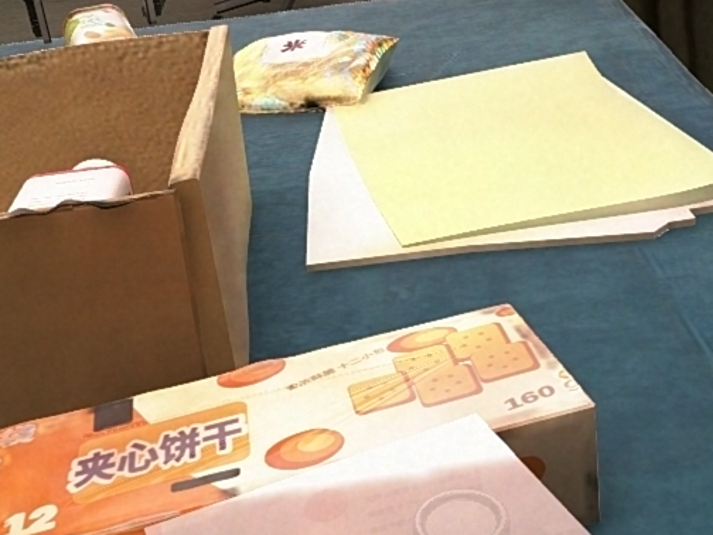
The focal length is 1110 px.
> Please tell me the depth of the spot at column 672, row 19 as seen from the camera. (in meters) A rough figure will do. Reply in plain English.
Seen from the camera, the spot at column 672, row 19 lies at a depth of 1.34 m.
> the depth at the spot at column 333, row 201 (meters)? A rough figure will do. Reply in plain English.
The depth of the spot at column 333, row 201 is 0.72 m.
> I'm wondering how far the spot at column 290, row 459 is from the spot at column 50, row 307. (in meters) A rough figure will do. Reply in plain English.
The Euclidean distance from the spot at column 50, row 307 to the spot at column 290, row 459 measures 0.15 m.
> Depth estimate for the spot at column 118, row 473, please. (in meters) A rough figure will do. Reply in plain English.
The distance between the camera and the spot at column 118, row 473 comes out to 0.40 m.
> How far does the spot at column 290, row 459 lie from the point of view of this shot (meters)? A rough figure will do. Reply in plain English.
Relative to the camera, the spot at column 290, row 459 sits at a depth of 0.39 m.
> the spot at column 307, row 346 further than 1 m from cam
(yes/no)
no
